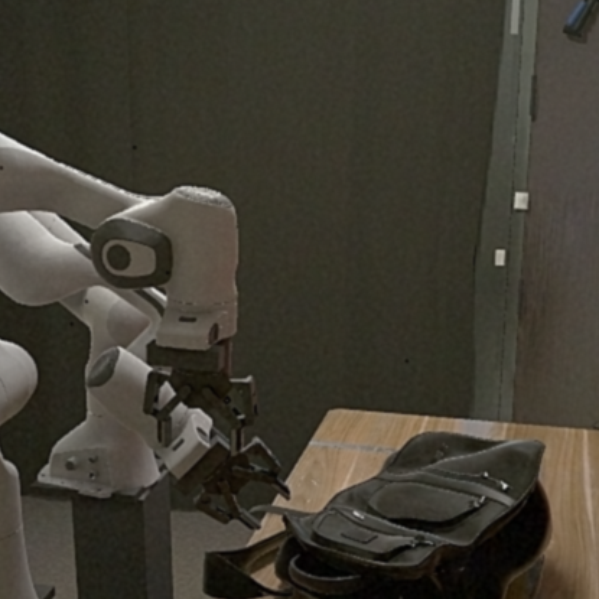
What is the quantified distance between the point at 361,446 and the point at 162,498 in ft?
1.386

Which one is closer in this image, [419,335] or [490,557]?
[490,557]

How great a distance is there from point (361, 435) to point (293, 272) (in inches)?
53.44

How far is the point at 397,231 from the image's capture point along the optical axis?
338.9cm

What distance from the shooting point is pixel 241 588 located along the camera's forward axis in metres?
1.516

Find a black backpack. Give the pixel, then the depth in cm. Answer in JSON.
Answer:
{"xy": [420, 526], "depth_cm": 156.8}

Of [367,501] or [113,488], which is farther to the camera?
[113,488]

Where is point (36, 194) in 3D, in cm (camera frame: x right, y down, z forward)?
(-33.8, -13.5, 137.0)

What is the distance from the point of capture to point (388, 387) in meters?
3.523

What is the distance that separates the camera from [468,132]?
3269mm

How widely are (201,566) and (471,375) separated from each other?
1.089 metres

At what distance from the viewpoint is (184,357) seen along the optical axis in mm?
1256

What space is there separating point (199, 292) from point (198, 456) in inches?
10.99

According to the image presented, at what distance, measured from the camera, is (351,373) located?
138.49 inches

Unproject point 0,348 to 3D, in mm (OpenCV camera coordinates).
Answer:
(-410, 68, 1453)

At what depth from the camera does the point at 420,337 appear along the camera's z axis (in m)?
3.451

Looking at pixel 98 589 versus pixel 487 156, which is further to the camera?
pixel 487 156

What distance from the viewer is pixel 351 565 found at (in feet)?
4.715
